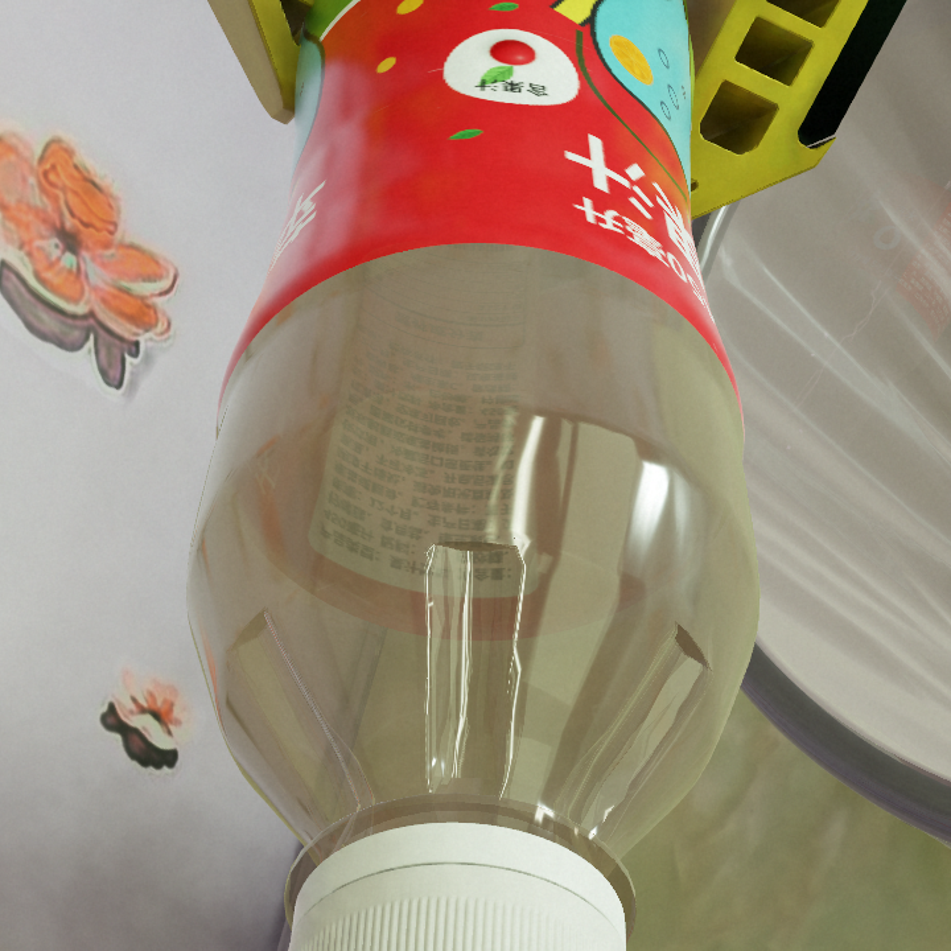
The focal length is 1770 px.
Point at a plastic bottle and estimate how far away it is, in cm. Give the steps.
Location: (506, 439)
Edges: (207, 474), (744, 474)
Size in pixels = 744 − 207 = 537 px
Real size ≈ 5.5 cm
Depth = focal length × real size ÷ size in pixels = 1770 × 5.5 ÷ 537 = 18.1 cm
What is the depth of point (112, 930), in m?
0.690
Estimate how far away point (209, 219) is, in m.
0.807
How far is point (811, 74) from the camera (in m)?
0.280
